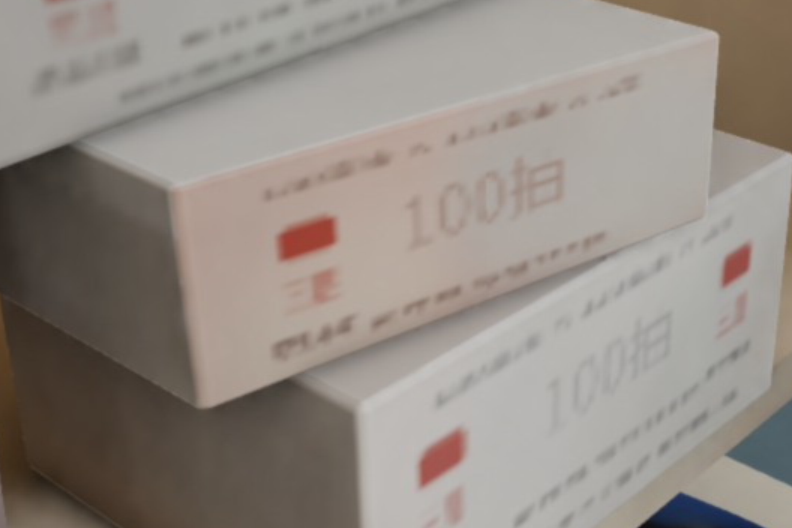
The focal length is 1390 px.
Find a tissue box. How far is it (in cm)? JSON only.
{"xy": [135, 251], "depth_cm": 25.0}
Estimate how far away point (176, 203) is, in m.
0.237
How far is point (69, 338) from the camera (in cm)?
32.2
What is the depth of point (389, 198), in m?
0.266
